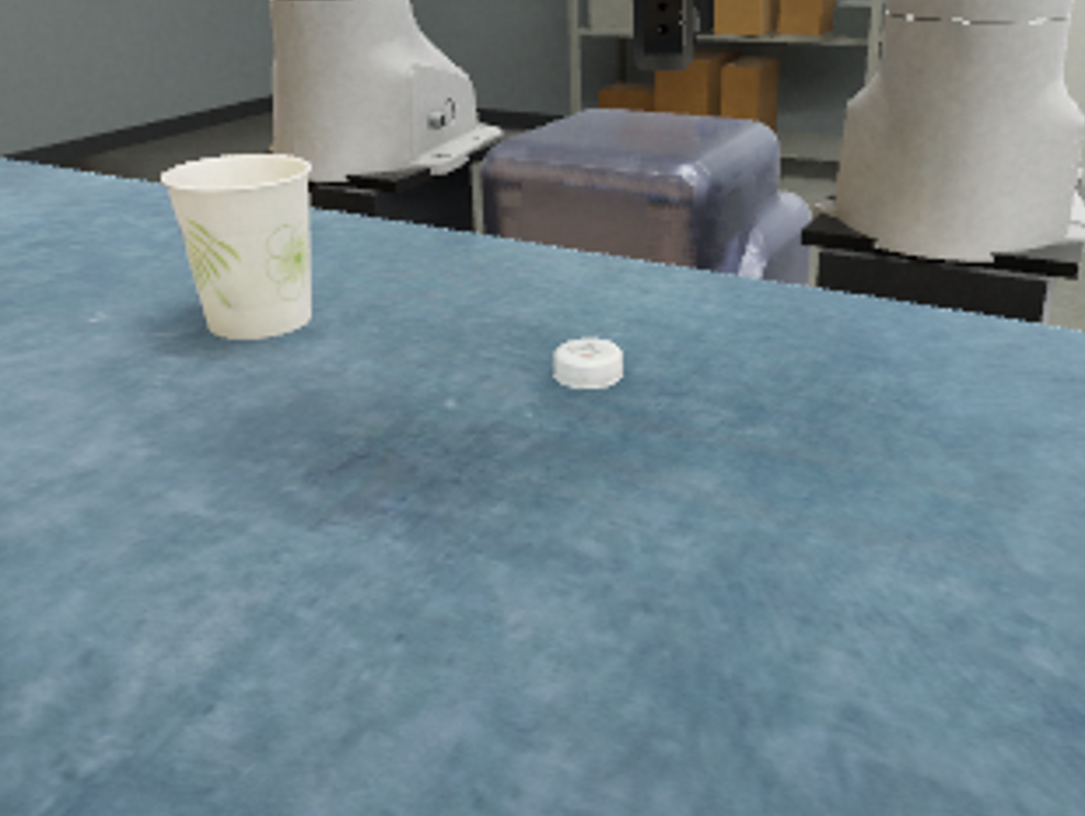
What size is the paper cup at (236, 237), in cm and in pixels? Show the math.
Real span ≈ 10.4 cm
Opposite edges: (236, 154), (236, 338)
Span in the image = 338 − 154 = 184 px
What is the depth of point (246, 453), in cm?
43.2
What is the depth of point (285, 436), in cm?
44.6
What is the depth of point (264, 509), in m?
0.392
